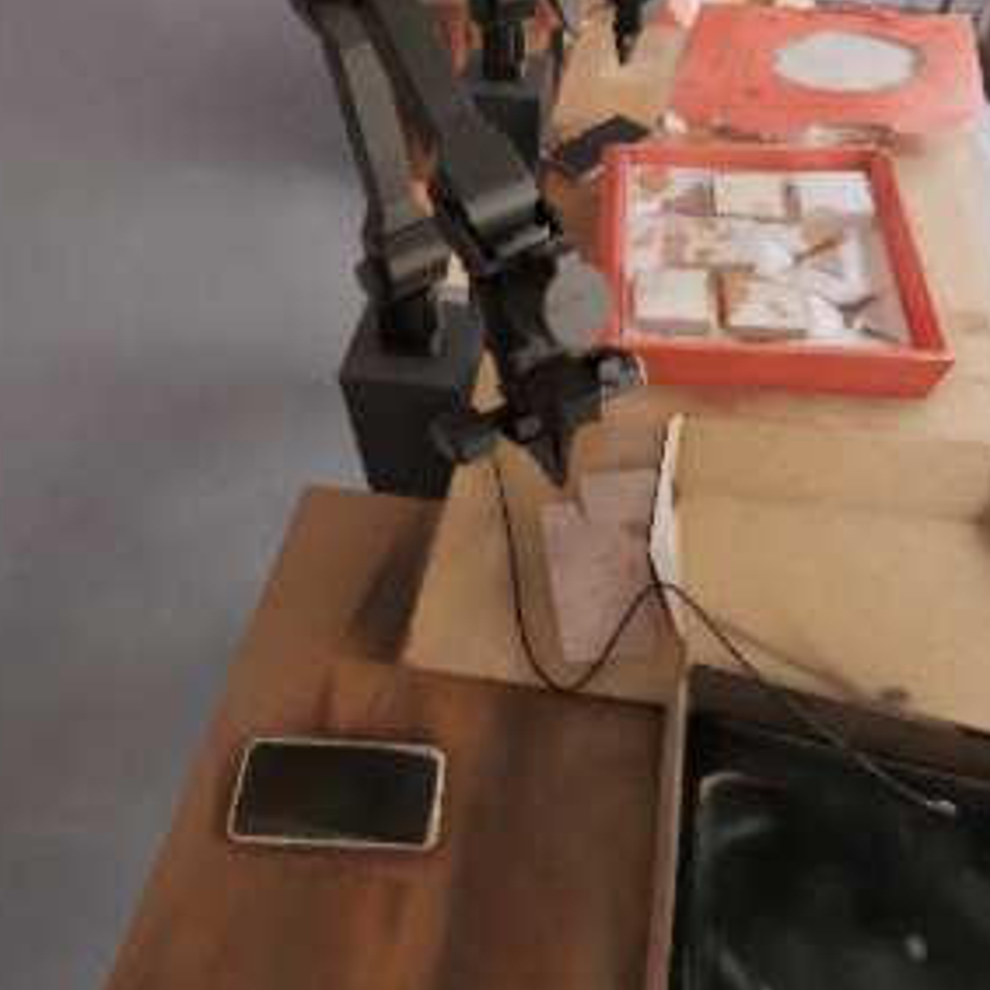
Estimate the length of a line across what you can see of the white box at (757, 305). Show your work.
Actual span ≈ 8.5 cm
Edges: (724, 304), (804, 308)
Span in the image = √((804 - 724)² + (308 - 304)²) = 80 px
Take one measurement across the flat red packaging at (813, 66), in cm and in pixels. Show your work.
Actual span ≈ 43.3 cm
Edges: (682, 66), (979, 66)
Span in the image = 979 - 682 = 297 px
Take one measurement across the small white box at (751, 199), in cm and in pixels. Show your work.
Actual span ≈ 8.5 cm
Edges: (710, 199), (779, 199)
Span in the image = 779 - 710 = 69 px
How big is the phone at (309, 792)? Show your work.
Actual span ≈ 16.0 cm
Edges: (238, 789), (440, 799)
Span in the image = √((440 - 238)² + (799 - 789)²) = 202 px
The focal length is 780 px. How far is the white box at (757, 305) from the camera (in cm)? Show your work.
Depth = focal length × actual span / span in the image = 780 × 8.5 / 80 = 82.9 cm
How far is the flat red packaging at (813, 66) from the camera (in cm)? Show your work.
Depth = focal length × actual span / span in the image = 780 × 43.3 / 297 = 113.7 cm
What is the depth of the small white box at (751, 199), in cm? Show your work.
Depth = focal length × actual span / span in the image = 780 × 8.5 / 69 = 96.1 cm
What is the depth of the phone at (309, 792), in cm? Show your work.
Depth = focal length × actual span / span in the image = 780 × 16.0 / 202 = 61.8 cm
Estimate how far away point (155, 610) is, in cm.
150.8
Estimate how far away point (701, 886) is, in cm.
53.2
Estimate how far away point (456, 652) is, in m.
0.684
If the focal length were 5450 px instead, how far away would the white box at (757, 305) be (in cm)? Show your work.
Depth = focal length × actual span / span in the image = 5450 × 8.5 / 80 = 579.1 cm
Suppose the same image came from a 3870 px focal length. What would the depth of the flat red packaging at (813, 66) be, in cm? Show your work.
Depth = focal length × actual span / span in the image = 3870 × 43.3 / 297 = 564.2 cm
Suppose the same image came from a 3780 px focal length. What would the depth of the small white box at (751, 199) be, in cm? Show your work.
Depth = focal length × actual span / span in the image = 3780 × 8.5 / 69 = 465.7 cm
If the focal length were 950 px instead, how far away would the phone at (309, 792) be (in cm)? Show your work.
Depth = focal length × actual span / span in the image = 950 × 16.0 / 202 = 75.2 cm
